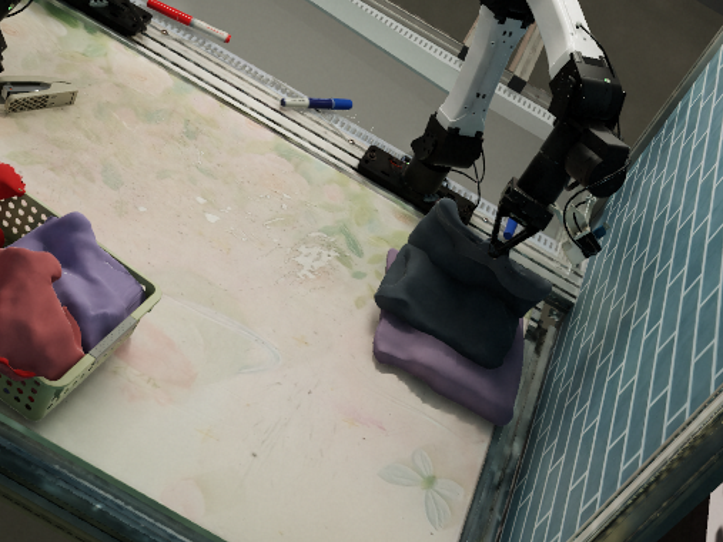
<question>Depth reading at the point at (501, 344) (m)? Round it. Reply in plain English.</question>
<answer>The point at (501, 344) lies at roughly 1.6 m from the camera.</answer>
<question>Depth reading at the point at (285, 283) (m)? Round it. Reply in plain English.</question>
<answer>The point at (285, 283) lies at roughly 1.6 m from the camera.</answer>
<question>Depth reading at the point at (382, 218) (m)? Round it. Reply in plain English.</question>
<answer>The point at (382, 218) lies at roughly 1.8 m from the camera.</answer>
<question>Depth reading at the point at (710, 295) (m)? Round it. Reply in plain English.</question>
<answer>The point at (710, 295) lies at roughly 1.2 m from the camera.</answer>
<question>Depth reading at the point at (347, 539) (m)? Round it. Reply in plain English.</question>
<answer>The point at (347, 539) lies at roughly 1.4 m from the camera.</answer>
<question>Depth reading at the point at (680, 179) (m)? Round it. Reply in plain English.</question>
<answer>The point at (680, 179) lies at roughly 1.6 m from the camera.</answer>
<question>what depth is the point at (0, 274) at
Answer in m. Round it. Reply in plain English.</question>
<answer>From the lens, the point at (0, 274) is about 1.3 m away.</answer>
